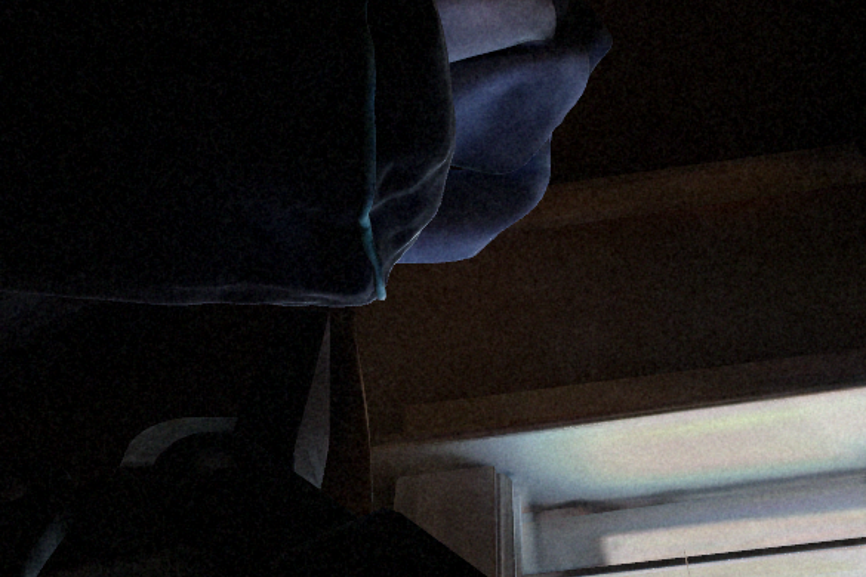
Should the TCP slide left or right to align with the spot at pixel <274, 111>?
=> left
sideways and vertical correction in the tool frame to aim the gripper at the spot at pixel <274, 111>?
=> 0.083 m left, 0.015 m down
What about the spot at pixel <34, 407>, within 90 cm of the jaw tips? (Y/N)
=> Y
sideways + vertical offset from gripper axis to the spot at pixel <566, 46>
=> 0.034 m right, 0.036 m down
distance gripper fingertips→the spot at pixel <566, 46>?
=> approx. 0.429 m
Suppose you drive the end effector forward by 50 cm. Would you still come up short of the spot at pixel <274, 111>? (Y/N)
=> N
